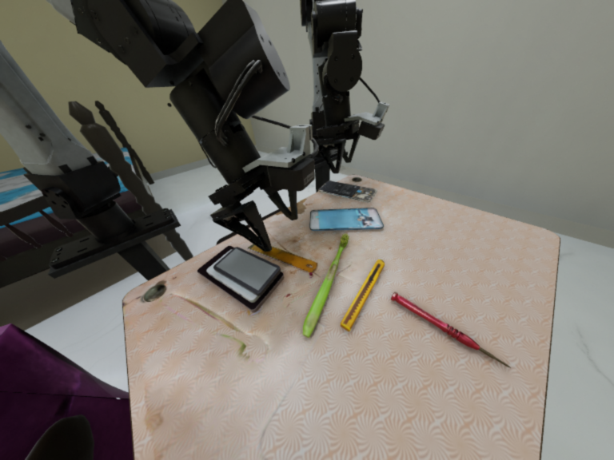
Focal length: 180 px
Depth reading at the blue slab at pixel [332, 216]?
A: 8.6 in
B: 16.3 in
B
Estimate the distance from the camera to the yellow box cutter at pixel [356, 309].
A: 21.6 in
B: 14.2 in
C: 9.3 in
C
Estimate the distance from the camera to the point at [353, 240].
A: 13.7 in
B: 8.2 in
C: 22.9 in
A
I'd like to know how much farther the point at [333, 207] is than the red screwdriver at pixel [436, 322] from where the camera is.
A: 4.7 in
B: 9.0 in
B
please estimate depth for the point at [205, 357]
A: 1.8 in
B: 3.9 in
C: 8.4 in
C
